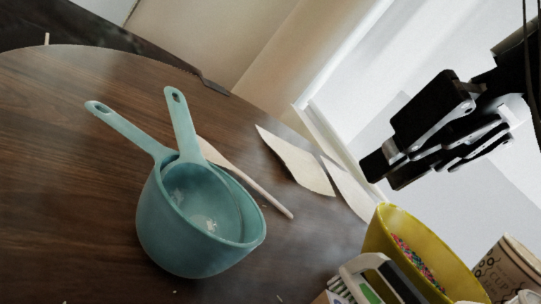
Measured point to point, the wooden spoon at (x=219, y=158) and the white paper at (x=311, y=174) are 21.3 cm apart.
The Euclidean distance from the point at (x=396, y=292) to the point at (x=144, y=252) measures 22.9 cm.
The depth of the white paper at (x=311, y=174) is 68.5 cm.
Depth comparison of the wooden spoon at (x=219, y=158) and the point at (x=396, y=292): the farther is the wooden spoon at (x=219, y=158).
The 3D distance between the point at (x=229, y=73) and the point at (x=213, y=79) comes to 7.8 cm.
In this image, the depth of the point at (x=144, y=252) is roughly 32.4 cm.
